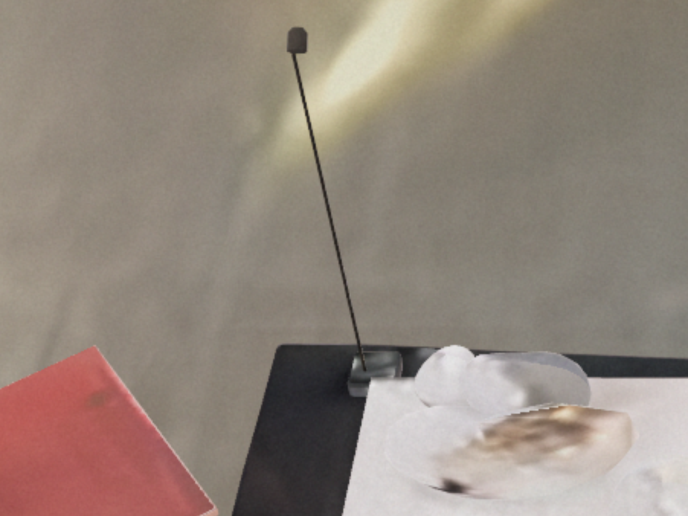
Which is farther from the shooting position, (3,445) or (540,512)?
(3,445)

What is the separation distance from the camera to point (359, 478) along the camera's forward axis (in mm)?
3464

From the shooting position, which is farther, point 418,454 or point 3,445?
point 3,445

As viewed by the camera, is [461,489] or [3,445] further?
[3,445]

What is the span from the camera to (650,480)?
329.5 centimetres

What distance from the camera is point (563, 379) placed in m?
3.37

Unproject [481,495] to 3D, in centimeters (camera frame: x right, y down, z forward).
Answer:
(16.5, 28.6, 337.7)

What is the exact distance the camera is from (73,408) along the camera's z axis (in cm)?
364.7

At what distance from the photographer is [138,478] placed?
3532 millimetres

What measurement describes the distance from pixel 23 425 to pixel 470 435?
63.5cm

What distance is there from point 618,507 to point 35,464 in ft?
2.52

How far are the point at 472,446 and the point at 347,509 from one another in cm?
19.0

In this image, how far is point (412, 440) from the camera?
3.38m

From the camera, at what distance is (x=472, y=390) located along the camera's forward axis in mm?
3387

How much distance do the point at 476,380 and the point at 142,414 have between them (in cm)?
48.5

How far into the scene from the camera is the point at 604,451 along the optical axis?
3.30 m

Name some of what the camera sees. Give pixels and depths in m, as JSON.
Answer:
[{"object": "red notebook", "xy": [73, 449], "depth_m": 3.589}, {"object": "white rectangular slab", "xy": [488, 451], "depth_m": 3.332}, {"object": "dark grey block", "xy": [389, 361], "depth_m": 3.656}]

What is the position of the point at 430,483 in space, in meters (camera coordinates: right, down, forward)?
(0.105, 0.272, 3.383)
